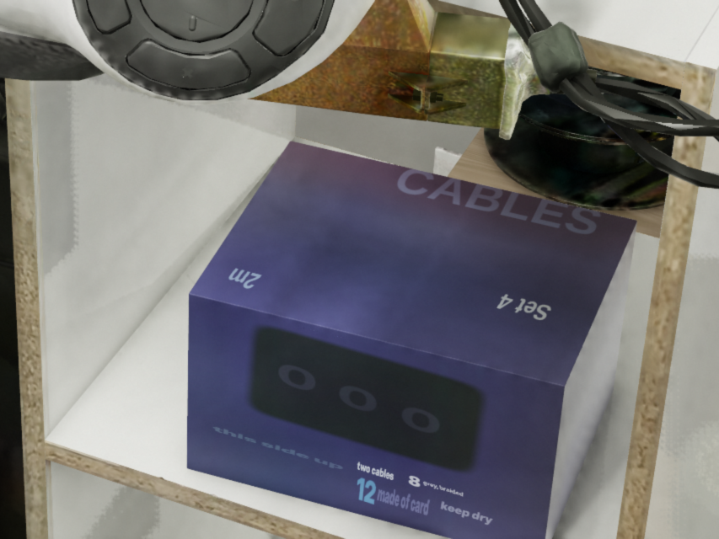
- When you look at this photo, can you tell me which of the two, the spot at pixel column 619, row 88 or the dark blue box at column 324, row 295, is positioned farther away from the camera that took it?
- the dark blue box at column 324, row 295
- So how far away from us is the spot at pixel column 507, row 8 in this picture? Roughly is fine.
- 81 cm
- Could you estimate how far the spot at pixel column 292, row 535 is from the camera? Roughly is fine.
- 119 cm
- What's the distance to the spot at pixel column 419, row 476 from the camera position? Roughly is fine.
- 116 cm
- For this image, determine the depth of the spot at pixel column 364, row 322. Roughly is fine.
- 113 cm
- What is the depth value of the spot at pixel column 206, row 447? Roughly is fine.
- 120 cm
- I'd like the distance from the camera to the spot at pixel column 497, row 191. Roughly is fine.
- 122 cm
